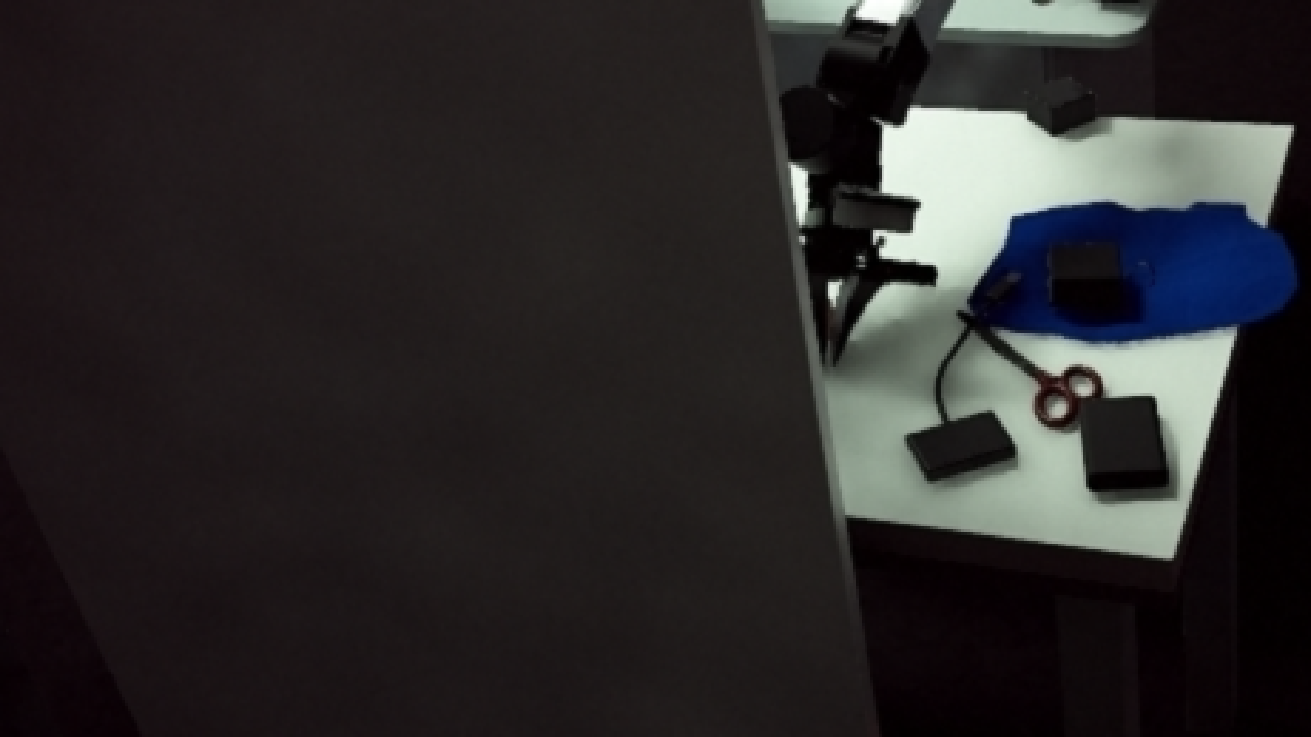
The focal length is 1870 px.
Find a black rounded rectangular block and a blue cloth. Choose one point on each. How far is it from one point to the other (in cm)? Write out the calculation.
Black rounded rectangular block: at (1113, 428), depth ~ 138.1 cm
Blue cloth: at (1190, 260), depth ~ 155.8 cm
Offset in the image plane ~ 16.4 cm
Depth offset = 155.8 - 138.1 = 17.7 cm
Distance = sqrt(offset in the image plane**2 + depth offset**2) = sqrt(16.4**2 + 17.7**2) = 24.1 cm
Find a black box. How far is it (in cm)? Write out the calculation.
Location: (1059, 98)
Opposite edges: (1027, 119), (1091, 93)
Span in the image = sqrt((1091 - 1027)**2 + (119 - 93)**2) = 69 px
Real span ~ 6.6 cm
Distance = focal length * real span / span in the image = 1870 * 6.6 / 69 = 178.9 cm
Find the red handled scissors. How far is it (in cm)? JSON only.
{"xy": [1050, 388], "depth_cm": 144.8}
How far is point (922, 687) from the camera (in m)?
2.246
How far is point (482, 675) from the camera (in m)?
1.623
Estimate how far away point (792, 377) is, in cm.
128.6
